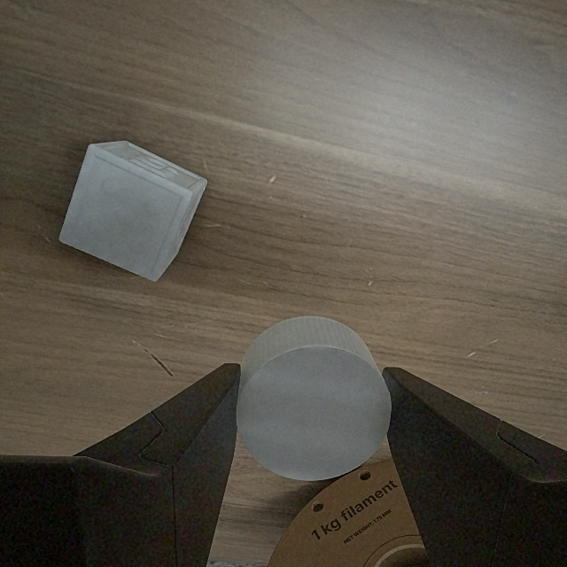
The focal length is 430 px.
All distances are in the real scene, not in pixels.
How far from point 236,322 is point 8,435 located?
19.7cm

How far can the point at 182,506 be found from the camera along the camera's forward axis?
0.06 m

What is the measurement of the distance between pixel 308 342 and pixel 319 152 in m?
0.18

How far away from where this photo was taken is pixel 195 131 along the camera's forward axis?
0.25 meters

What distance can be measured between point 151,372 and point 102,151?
162 millimetres

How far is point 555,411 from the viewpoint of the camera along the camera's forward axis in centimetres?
32.3

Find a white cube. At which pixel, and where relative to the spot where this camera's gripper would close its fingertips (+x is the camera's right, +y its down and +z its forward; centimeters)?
[126,221], offset (-8.4, -5.7, 10.4)

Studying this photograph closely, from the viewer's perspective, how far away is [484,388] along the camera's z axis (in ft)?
1.03

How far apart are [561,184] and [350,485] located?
0.832 ft

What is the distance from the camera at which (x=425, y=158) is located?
25.7 centimetres

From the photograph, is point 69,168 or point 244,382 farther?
point 69,168

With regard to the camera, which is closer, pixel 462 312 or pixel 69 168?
pixel 69 168

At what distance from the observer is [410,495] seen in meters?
0.09

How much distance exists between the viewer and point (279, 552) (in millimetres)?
295

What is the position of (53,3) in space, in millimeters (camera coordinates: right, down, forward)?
(-121, -148, 225)

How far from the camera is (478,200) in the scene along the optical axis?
0.27 m

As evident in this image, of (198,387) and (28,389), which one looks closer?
(198,387)

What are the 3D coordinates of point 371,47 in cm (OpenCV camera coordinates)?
(4.9, -13.0, 23.5)
